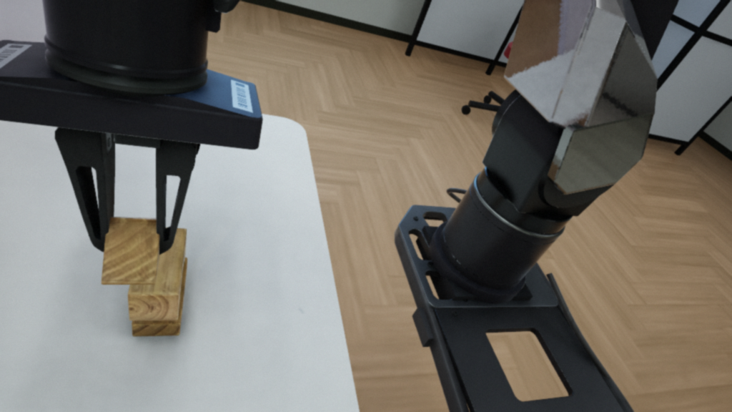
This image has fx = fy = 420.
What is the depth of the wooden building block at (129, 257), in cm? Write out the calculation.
Actual size ≈ 3.4 cm
Opposite edges: (129, 284), (131, 217)
Size in the image = sqrt((131 - 129)^2 + (284 - 217)^2) = 67 px
Depth = focal length * actual size / size in the image = 420 * 3.4 / 67 = 21.3 cm
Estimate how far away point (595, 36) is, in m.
0.21
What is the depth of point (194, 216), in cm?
38.0
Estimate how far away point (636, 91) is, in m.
0.23
